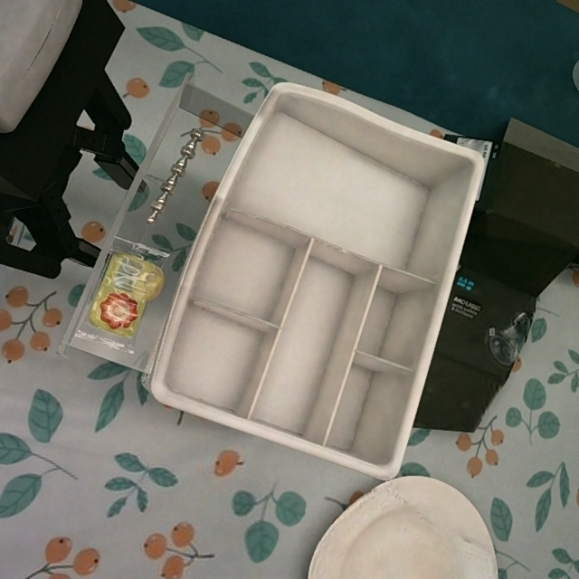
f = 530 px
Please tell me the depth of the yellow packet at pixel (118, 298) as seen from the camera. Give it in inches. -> 13.7 inches
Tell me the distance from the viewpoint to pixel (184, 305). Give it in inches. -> 11.9 inches
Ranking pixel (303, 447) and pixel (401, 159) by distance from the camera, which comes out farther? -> pixel (401, 159)
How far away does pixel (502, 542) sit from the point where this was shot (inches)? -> 22.8 inches
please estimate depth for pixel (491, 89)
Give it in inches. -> 26.2 inches
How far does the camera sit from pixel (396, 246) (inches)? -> 14.7 inches
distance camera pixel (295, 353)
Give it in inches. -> 13.4 inches
